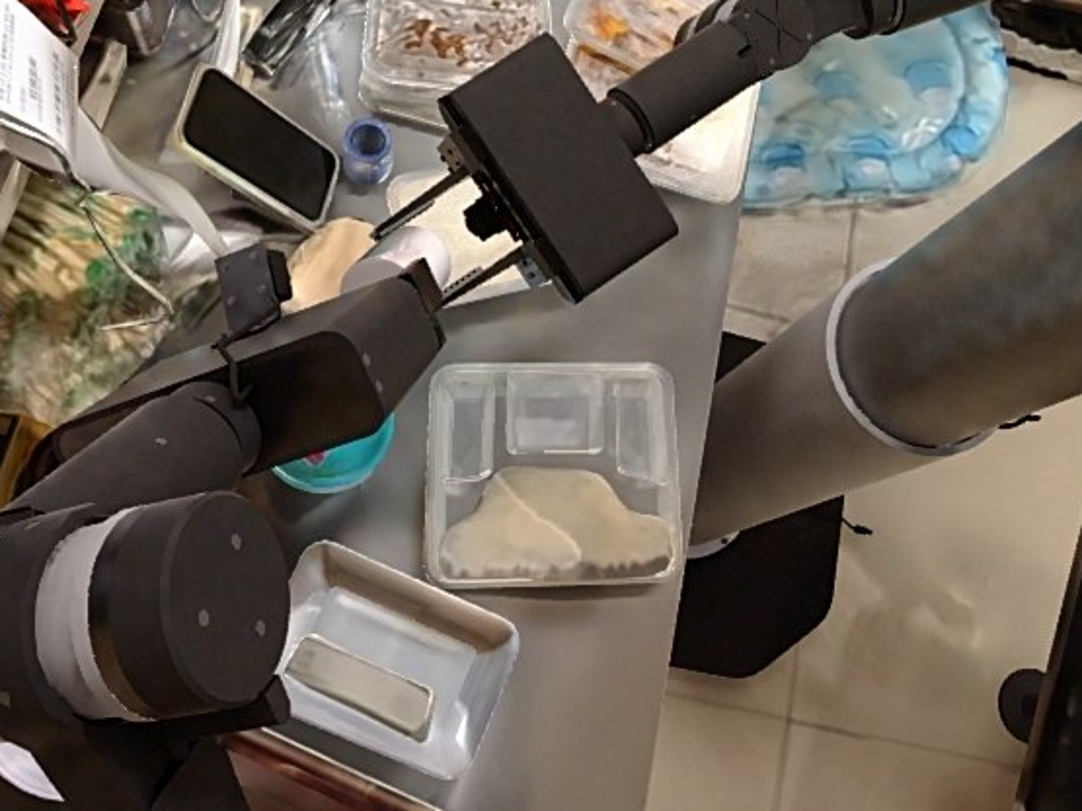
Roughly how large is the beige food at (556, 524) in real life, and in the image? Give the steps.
Real span ~ 16.5 cm
Edge pixels: (464, 519), (668, 530)
Span in the image = sqrt((668 - 464)**2 + (530 - 519)**2) = 204 px
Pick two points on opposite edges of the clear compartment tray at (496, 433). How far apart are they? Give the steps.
Real span ~ 20.4 cm
Edge pixels: (427, 475), (677, 475)
Span in the image = 677 - 427 = 250 px
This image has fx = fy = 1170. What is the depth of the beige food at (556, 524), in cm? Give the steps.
Depth = focal length * real span / span in the image = 1170 * 16.5 / 204 = 94.6 cm
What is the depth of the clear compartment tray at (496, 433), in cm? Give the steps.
Depth = focal length * real span / span in the image = 1170 * 20.4 / 250 = 95.5 cm
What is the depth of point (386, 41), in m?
1.000
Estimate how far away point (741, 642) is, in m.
1.692
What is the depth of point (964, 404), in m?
0.878
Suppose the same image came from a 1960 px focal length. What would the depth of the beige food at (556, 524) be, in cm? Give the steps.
Depth = focal length * real span / span in the image = 1960 * 16.5 / 204 = 158.5 cm
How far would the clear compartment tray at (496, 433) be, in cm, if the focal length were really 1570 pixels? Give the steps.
Depth = focal length * real span / span in the image = 1570 * 20.4 / 250 = 128.1 cm
